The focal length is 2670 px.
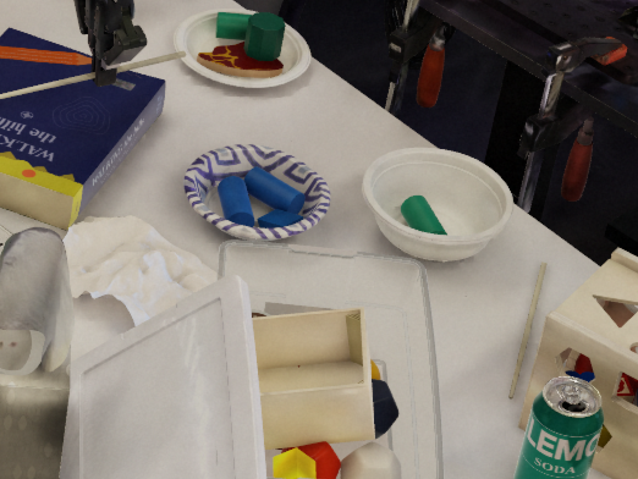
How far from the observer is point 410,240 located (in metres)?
2.677

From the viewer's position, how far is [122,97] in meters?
2.795

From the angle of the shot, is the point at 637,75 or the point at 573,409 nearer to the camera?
the point at 573,409

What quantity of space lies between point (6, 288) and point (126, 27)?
41.9 centimetres

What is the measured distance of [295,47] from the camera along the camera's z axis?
297.6 centimetres

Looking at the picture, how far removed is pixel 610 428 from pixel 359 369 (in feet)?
0.783

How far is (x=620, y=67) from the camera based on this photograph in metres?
2.764

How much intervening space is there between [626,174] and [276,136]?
146.7 centimetres

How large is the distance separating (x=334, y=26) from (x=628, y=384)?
1975 mm

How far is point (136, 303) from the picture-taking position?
8.422ft

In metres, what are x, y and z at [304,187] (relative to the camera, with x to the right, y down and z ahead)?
(-0.014, -0.053, 2.751)

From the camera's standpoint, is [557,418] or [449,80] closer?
[557,418]

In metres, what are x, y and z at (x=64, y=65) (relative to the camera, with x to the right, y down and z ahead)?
(-0.269, -0.184, 2.826)

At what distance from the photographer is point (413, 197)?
2.741 m

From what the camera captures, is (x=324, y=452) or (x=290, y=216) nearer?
(x=324, y=452)

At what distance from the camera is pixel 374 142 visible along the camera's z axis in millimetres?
2874

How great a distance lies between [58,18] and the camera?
297.2 centimetres
